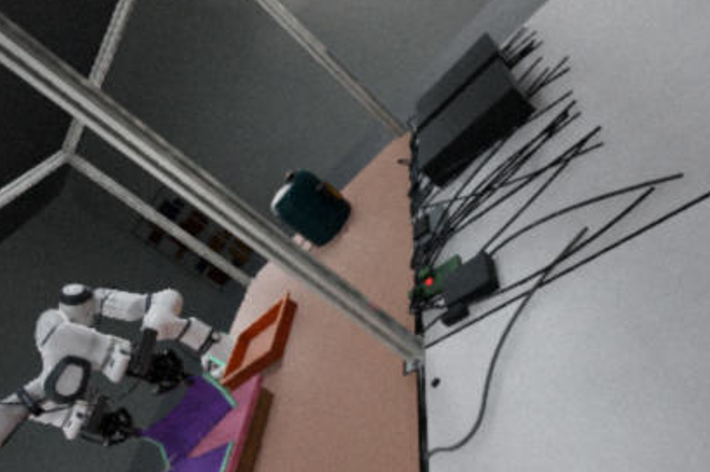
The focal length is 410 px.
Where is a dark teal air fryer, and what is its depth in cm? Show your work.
Position in the image: (327, 209)
Edge pixels: (282, 185), (340, 228)
Size in the image = sqrt((340 - 282)**2 + (228 - 185)**2) = 72 px
True size ~ 27.4 cm
Distance = focal length * true size / size in the image = 410 * 27.4 / 72 = 156.0 cm
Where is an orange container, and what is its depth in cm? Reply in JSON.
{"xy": [249, 353], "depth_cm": 164.5}
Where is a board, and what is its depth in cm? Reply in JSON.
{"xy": [236, 422], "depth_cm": 113.5}
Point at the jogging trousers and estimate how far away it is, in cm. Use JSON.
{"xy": [205, 399], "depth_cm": 117.5}
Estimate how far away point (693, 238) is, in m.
0.513
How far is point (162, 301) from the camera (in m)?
1.672
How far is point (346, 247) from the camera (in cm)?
145.5
